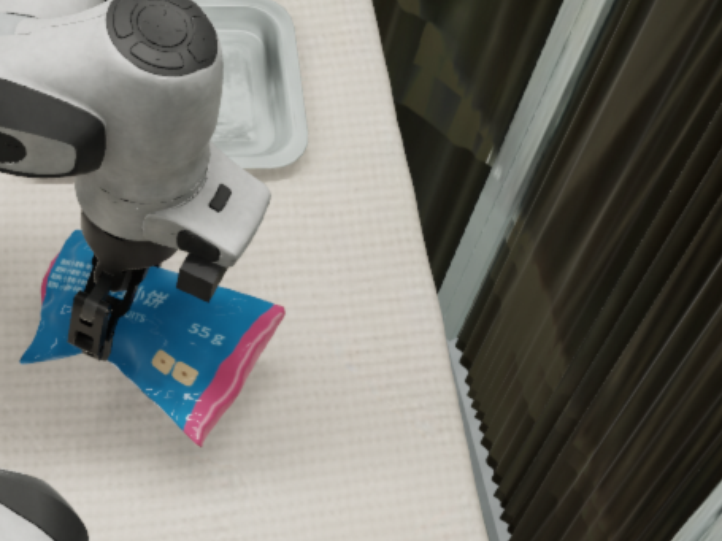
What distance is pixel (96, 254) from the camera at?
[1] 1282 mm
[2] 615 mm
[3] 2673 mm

1

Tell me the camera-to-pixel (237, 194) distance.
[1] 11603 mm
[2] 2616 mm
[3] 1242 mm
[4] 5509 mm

3

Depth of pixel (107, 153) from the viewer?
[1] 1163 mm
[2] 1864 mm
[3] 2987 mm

1

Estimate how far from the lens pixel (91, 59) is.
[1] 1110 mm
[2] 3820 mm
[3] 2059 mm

1

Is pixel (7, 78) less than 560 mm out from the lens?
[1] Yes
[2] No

2

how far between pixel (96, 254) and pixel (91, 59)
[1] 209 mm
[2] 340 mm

1

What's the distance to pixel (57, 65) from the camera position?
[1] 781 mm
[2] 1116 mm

2

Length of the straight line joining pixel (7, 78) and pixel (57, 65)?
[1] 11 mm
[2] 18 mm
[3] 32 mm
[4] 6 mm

3

